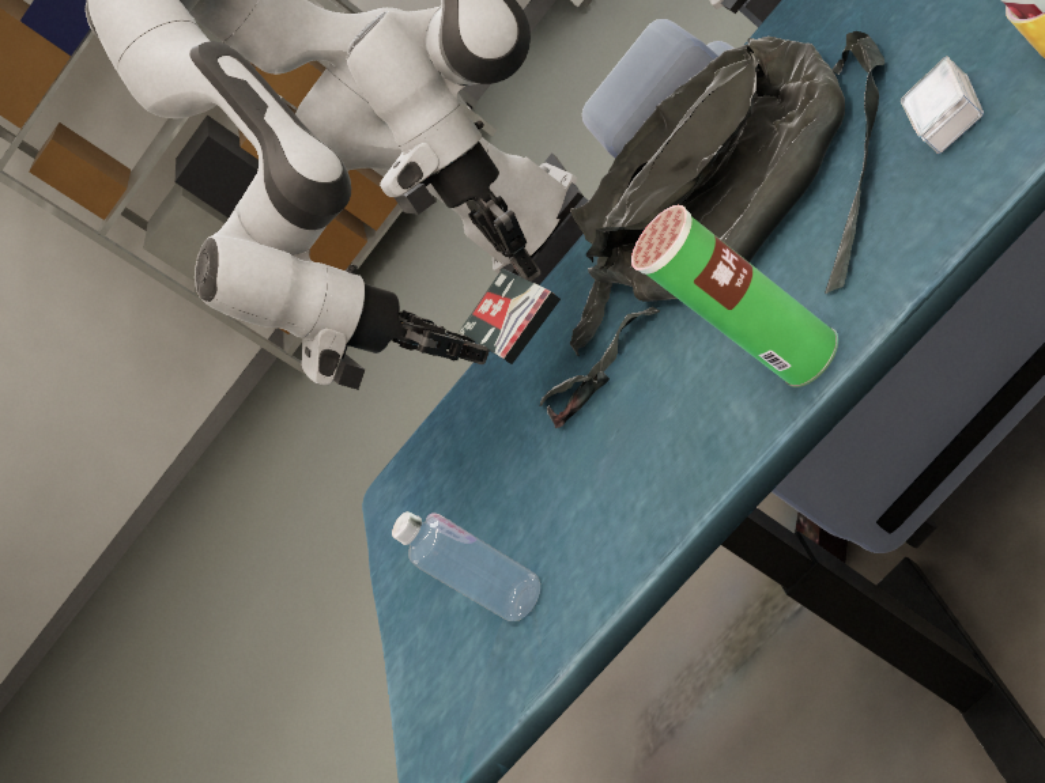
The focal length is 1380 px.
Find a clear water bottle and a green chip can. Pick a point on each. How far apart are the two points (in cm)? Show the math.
Clear water bottle: pixel (493, 571), depth ≈ 144.0 cm
Green chip can: pixel (739, 283), depth ≈ 123.7 cm
Gap across the image ≈ 36.4 cm
Depth gap = 144.0 - 123.7 = 20.3 cm
Total distance = √(gap across the image² + depth gap²) = √(36.4² + 20.3²) = 41.7 cm
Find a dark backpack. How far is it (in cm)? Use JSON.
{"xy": [762, 132], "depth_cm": 158.1}
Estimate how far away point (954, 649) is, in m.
1.91
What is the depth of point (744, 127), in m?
1.61
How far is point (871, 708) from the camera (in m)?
2.10
